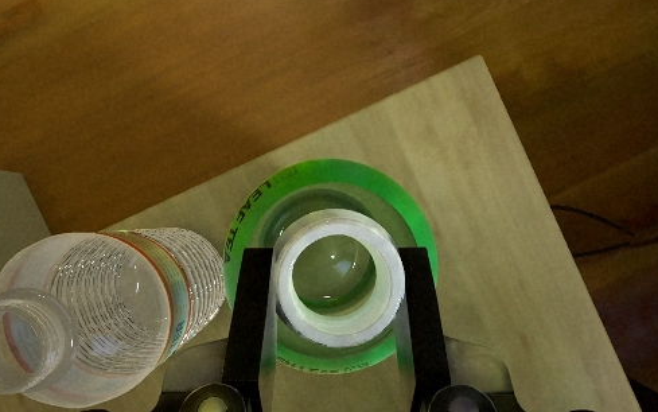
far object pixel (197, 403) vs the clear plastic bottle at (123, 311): the clear plastic bottle at (123, 311)
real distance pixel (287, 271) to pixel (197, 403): 31 mm
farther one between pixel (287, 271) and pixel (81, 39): pixel (81, 39)
